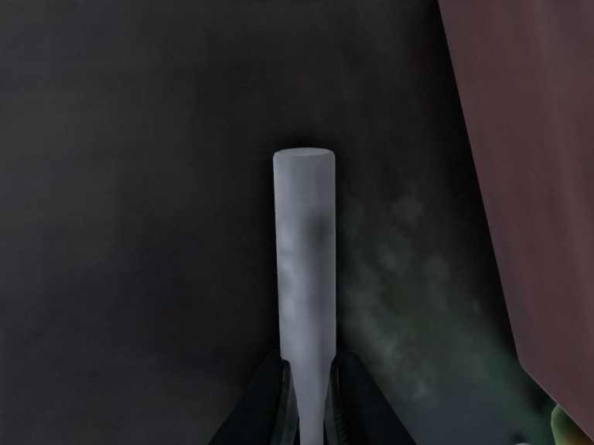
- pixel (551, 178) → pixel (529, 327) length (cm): 3.6
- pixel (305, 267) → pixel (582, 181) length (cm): 4.1
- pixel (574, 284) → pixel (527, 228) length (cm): 1.2
